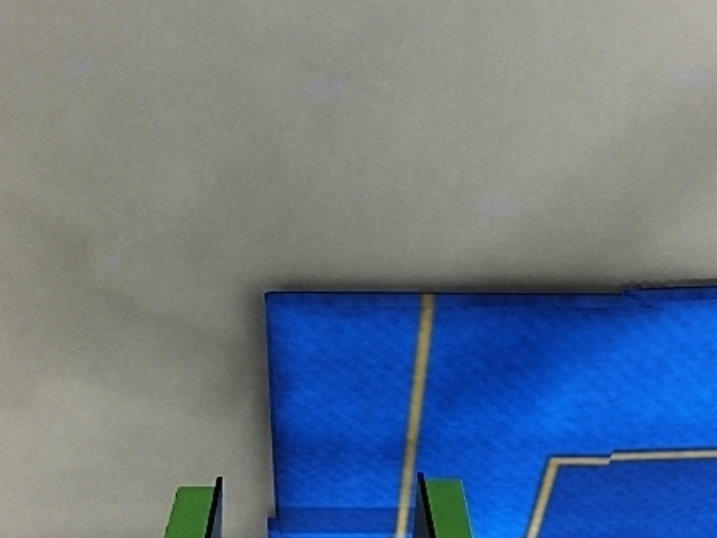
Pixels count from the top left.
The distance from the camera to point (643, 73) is 136 mm.
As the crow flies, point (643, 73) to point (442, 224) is 41 mm.
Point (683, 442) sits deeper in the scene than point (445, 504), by 39 mm.
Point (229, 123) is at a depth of 139 mm.
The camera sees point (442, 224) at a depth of 152 mm.
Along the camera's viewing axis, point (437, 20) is 130 mm out.
